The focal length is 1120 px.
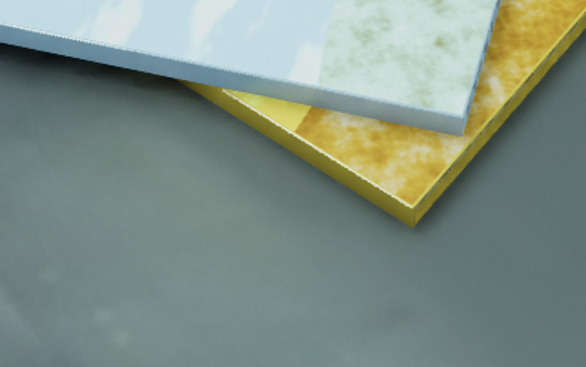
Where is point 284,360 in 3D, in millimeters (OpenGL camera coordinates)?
(-3, -58, -373)

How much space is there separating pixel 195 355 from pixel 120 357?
2.4 cm

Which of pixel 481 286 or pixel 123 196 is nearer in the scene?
pixel 481 286

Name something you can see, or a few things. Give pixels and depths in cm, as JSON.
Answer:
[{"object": "yellow hardback", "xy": [387, 159], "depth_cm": 39.9}]

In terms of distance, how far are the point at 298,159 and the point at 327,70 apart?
0.116ft

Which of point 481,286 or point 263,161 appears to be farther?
point 263,161

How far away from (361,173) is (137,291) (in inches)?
3.44

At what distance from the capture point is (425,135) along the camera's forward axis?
403mm

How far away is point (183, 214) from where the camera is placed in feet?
1.340

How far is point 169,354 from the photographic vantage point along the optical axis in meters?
0.378

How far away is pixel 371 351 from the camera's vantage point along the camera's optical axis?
372 mm

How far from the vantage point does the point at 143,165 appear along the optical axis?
42.2 cm

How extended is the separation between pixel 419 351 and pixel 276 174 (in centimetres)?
8.8

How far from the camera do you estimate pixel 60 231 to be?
0.409 meters

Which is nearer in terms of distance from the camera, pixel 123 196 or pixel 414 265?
pixel 414 265

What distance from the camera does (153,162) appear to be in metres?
0.423

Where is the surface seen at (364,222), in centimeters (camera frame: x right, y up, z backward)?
(2.5, -1.4, -40.0)

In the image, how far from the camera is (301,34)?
419mm
